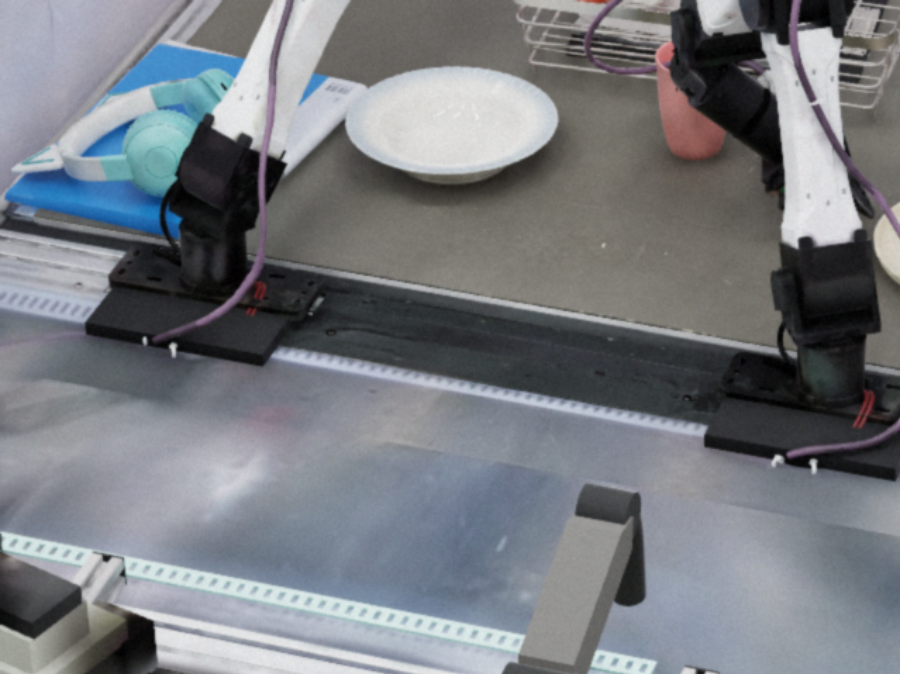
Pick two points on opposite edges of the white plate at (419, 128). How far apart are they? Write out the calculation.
Real size ≈ 21.1 cm
Edge pixels: (345, 125), (557, 125)
Apparent size = 557 − 345 = 212 px
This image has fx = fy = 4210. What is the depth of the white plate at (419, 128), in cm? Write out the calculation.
Distance from the camera = focal length × real size / apparent size = 4210 × 21.1 / 212 = 419.0 cm
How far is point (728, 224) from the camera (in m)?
4.133
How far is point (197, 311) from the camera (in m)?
3.971
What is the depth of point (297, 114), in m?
4.274
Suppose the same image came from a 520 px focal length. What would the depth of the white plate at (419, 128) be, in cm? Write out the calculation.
Distance from the camera = focal length × real size / apparent size = 520 × 21.1 / 212 = 51.8 cm
